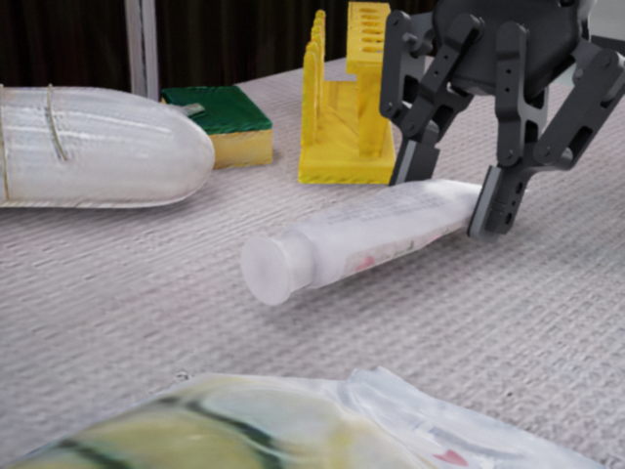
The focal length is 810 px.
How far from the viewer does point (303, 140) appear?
0.543 m

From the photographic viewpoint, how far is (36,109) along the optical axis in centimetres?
43.1

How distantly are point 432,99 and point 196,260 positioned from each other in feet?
0.483

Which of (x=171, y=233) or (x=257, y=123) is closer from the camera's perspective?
(x=171, y=233)

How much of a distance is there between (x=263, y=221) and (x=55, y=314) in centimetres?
13.8

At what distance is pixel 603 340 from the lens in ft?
1.173

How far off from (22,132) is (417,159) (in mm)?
209

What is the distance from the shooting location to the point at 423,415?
0.886 ft

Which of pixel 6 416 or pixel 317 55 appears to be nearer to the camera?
pixel 6 416

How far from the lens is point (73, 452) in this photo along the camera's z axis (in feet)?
0.667

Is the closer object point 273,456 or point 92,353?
point 273,456

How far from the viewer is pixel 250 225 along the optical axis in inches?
17.95

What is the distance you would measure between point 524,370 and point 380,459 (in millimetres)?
168

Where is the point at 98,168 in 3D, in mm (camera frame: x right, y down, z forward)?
(-115, -36, 434)

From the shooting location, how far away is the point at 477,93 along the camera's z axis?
16.54 inches

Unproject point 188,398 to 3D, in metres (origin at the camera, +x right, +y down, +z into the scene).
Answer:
(-0.035, 0.046, 0.226)

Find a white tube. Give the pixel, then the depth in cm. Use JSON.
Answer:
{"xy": [347, 229], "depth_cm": 35.4}

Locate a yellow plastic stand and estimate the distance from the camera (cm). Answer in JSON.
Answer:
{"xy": [328, 139], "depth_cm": 55.7}

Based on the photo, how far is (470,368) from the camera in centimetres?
33.5
